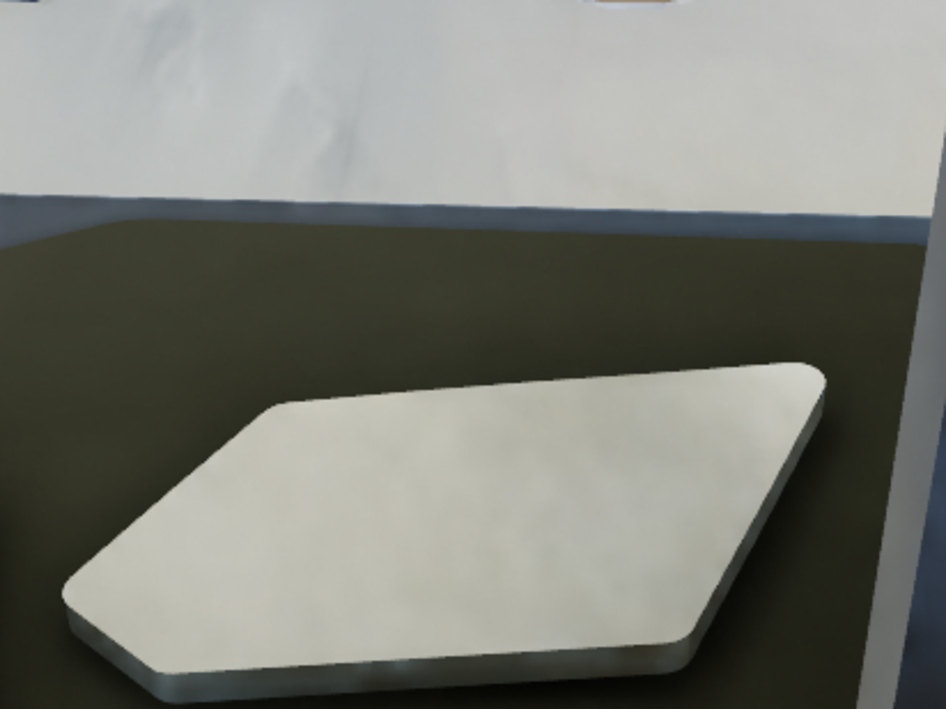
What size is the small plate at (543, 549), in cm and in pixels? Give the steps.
True size ≈ 6.6 cm
Edge pixels: (85, 565), (769, 515)
Apparent size = √((769 − 85)² + (565 − 515)²) = 686 px
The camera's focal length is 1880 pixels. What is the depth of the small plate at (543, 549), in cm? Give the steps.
Depth = focal length × true size / apparent size = 1880 × 6.6 / 686 = 18.1 cm
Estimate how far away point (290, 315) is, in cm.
22.2
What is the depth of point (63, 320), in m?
0.223
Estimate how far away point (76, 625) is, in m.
0.177
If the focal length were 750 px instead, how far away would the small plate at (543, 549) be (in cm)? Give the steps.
Depth = focal length × true size / apparent size = 750 × 6.6 / 686 = 7.2 cm
